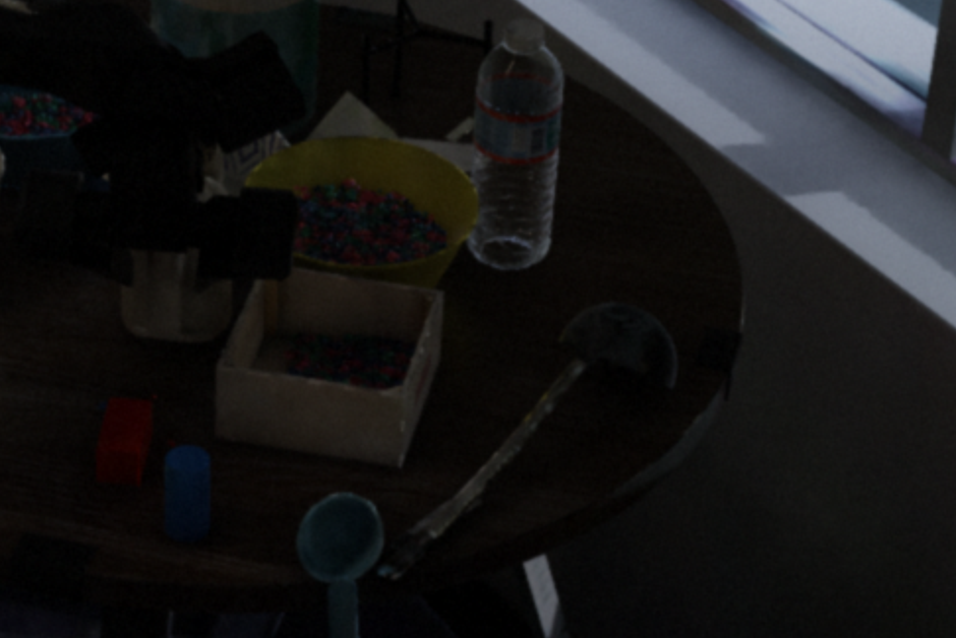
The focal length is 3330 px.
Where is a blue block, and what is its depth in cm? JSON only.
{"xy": [191, 526], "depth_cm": 221.4}
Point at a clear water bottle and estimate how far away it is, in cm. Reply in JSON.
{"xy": [506, 215], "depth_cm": 248.4}
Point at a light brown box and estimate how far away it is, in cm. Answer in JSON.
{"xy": [294, 386], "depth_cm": 228.2}
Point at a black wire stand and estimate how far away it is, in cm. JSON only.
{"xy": [408, 12], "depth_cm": 262.9}
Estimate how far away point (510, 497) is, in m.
2.30
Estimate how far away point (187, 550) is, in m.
2.22
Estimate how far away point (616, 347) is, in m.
2.35
